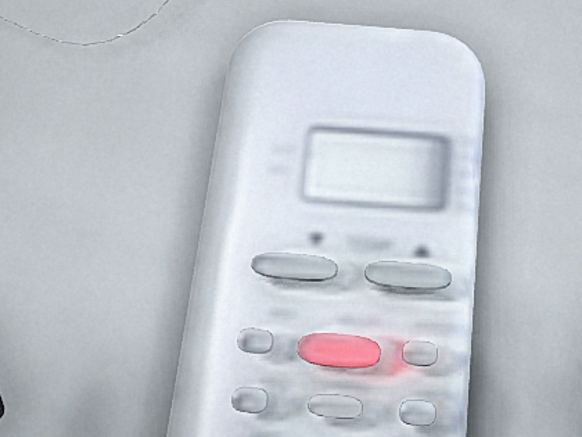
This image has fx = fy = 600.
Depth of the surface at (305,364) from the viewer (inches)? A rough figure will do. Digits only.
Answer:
4
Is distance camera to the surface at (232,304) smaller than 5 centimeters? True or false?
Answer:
false
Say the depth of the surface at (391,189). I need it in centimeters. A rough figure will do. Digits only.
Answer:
11
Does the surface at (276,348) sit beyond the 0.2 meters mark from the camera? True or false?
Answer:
false
